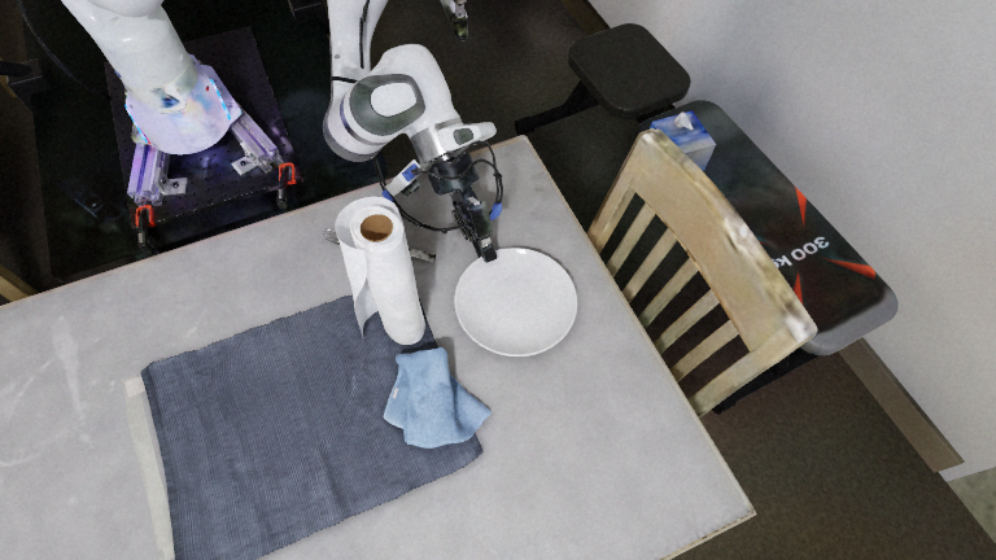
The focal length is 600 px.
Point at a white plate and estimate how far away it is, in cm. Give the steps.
Pixel: (498, 291)
Endpoints: (453, 302), (577, 302)
Apparent size = 577 - 453 = 124 px
True size: about 19.7 cm
Depth = focal length * true size / apparent size = 600 * 19.7 / 124 = 95.3 cm
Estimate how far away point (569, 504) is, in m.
0.841
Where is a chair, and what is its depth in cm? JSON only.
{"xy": [684, 187], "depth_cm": 96.3}
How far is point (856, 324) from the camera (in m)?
1.356
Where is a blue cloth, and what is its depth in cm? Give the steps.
Pixel: (435, 390)
Endpoints: (395, 357), (457, 443)
Apparent size = sqrt((457 - 395)^2 + (443 - 357)^2) = 106 px
True size: about 15.7 cm
Depth = focal length * true size / apparent size = 600 * 15.7 / 106 = 88.9 cm
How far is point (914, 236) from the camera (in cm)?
141.9
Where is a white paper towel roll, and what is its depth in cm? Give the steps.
Pixel: (380, 244)
Endpoints: (350, 280), (412, 265)
Apparent size = sqrt((412 - 350)^2 + (280 - 265)^2) = 64 px
True size: about 8.2 cm
Depth = focal length * true size / apparent size = 600 * 8.2 / 64 = 76.9 cm
